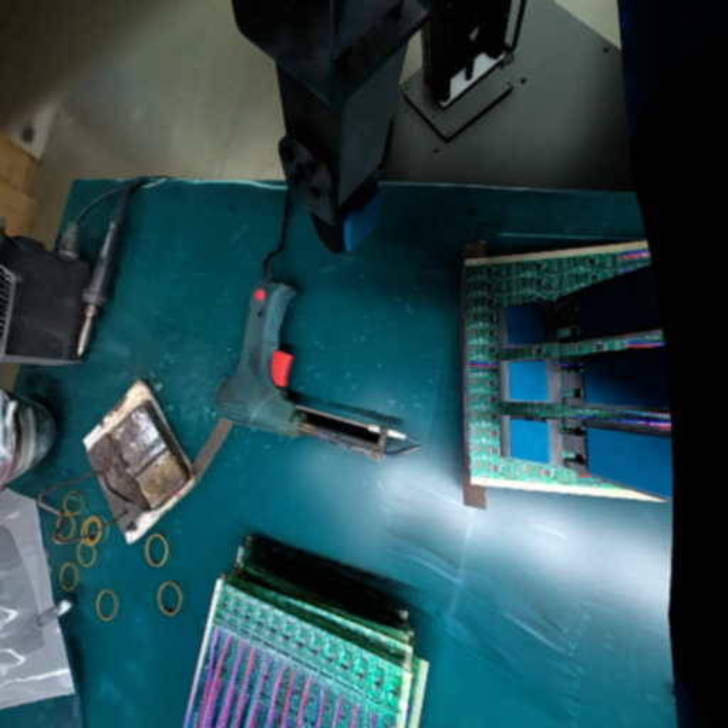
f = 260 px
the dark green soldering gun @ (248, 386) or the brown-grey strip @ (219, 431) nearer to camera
The dark green soldering gun
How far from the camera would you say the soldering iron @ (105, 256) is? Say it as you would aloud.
Thirty-five centimetres
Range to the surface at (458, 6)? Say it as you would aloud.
Forty-five centimetres
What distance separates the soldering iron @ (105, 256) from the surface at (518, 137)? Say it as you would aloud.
Seventy-eight centimetres
